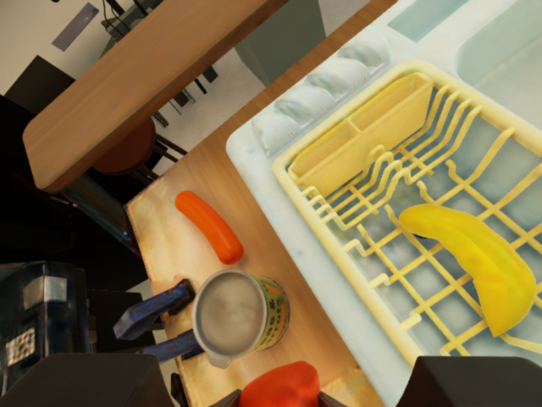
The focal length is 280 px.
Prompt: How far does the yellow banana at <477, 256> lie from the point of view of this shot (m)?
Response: Approximately 0.162 metres.

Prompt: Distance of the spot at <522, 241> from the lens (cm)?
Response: Approximately 17.7 centimetres.

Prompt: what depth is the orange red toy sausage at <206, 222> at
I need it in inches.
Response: Approximately 11.2 inches.

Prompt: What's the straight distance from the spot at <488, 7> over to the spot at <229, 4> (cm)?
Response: Approximately 22.1 centimetres.

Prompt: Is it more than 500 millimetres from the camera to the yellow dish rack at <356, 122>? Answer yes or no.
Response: No.

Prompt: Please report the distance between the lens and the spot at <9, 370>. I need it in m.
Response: Approximately 0.419 metres.

